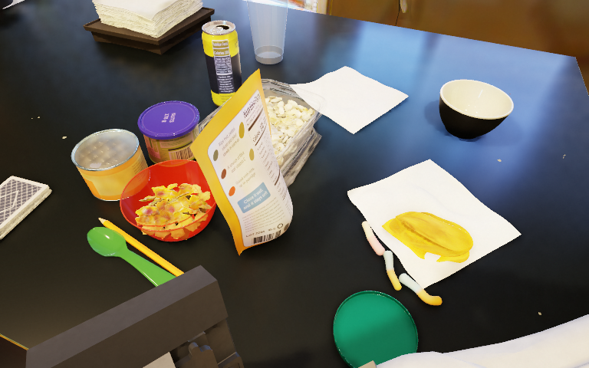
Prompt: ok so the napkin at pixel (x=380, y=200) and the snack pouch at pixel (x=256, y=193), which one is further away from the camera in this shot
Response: The napkin

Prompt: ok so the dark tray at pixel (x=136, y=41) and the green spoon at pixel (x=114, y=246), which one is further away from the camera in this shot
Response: The dark tray

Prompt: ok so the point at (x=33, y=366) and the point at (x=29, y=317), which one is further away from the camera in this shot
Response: The point at (x=29, y=317)

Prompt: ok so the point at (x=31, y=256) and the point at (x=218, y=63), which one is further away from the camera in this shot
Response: The point at (x=218, y=63)

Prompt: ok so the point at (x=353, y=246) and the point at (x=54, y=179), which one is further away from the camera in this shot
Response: The point at (x=54, y=179)

